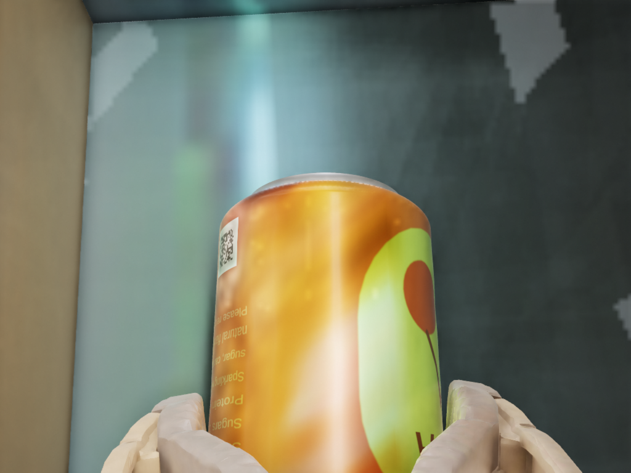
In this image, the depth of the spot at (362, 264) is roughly 183 millimeters.
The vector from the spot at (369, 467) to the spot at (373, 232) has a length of 60 millimeters.
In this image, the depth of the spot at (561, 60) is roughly 298 millimeters.
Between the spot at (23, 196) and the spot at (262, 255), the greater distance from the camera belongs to the spot at (23, 196).
